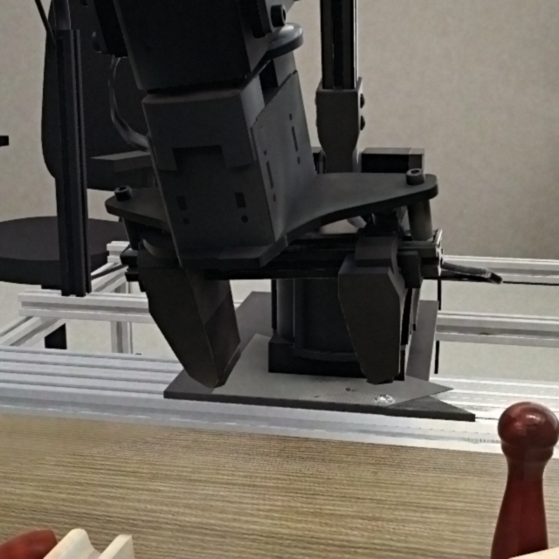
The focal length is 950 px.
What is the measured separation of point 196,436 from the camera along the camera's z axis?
52.3cm

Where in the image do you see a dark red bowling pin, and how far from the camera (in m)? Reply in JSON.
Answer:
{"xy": [521, 520], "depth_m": 0.293}

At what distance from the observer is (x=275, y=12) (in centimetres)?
21.9

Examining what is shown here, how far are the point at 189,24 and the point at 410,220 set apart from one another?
86 mm

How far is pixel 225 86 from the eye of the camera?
0.23 m

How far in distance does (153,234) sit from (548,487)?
0.890 ft

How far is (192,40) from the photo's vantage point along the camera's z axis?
222mm

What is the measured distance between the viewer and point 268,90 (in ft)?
0.83

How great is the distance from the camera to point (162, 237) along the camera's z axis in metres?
0.28

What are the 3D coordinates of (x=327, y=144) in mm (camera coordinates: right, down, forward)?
(29, -82, 575)

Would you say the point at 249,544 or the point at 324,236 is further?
the point at 249,544

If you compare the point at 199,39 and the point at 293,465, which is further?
the point at 293,465

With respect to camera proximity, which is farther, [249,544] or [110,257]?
[110,257]

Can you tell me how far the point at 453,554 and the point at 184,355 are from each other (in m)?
0.17

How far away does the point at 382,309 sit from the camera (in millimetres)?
269

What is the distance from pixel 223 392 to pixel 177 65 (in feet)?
1.20

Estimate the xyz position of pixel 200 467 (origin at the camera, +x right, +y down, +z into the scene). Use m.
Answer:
(-0.040, 0.096, 0.484)

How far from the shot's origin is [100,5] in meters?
0.23
